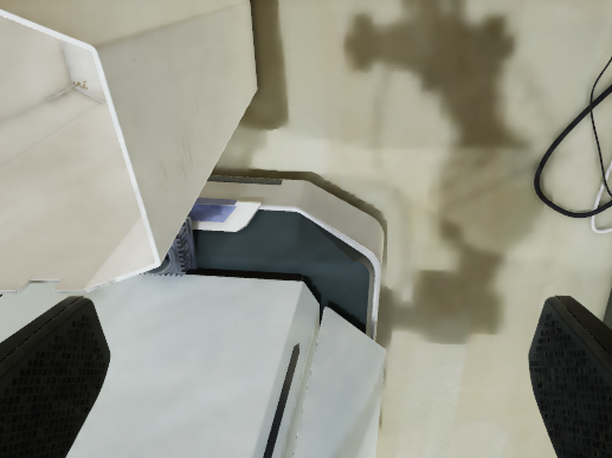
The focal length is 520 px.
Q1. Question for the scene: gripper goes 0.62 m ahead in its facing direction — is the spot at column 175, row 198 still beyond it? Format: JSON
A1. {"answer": false}

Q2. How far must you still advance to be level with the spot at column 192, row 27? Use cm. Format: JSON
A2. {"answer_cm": 37.2}

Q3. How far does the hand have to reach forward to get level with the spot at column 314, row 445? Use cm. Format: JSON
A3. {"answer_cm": 24.5}

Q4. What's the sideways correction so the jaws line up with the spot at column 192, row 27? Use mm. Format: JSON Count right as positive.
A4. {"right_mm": -120}

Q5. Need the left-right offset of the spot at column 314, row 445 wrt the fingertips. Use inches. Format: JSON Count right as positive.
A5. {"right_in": -1.1}

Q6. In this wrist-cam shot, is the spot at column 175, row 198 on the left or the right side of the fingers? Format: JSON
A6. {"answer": "left"}

